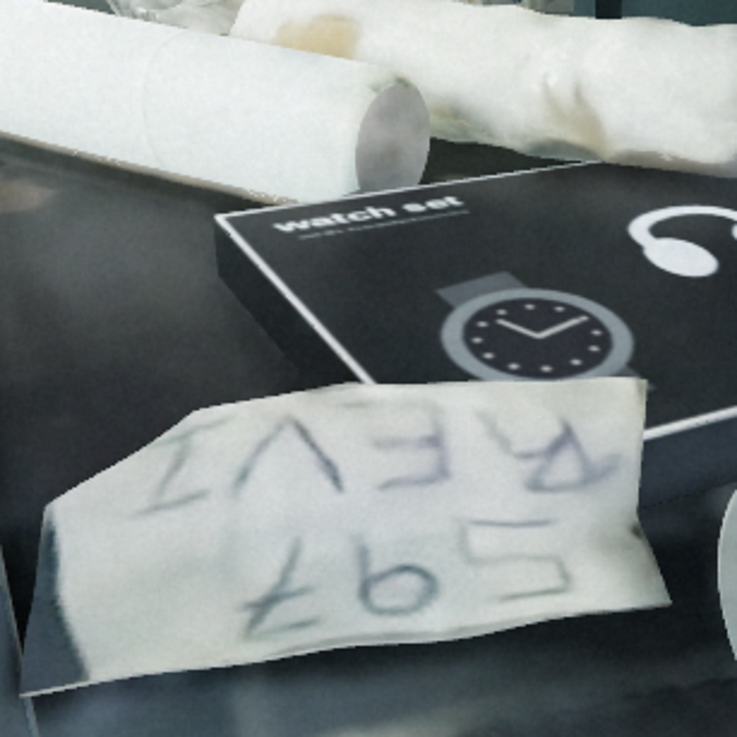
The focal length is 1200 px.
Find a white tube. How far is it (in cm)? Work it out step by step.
Position in the image: (85, 85)
Endpoints: (74, 157), (103, 14)
Apparent size = sqrt((103 - 74)^2 + (157 - 14)^2) = 146 px
True size: about 6.6 cm
Distance from the camera = focal length * true size / apparent size = 1200 * 6.6 / 146 = 54.2 cm
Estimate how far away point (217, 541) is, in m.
0.273
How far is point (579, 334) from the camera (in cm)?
38.7
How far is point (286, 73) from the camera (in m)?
0.496
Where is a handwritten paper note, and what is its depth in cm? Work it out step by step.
Position in the image: (546, 474)
Endpoints: (38, 559), (638, 479)
Apparent size = sqrt((638 - 38)^2 + (559 - 479)^2) = 605 px
True size: about 14.2 cm
Distance from the camera = focal length * true size / apparent size = 1200 * 14.2 / 605 = 28.2 cm
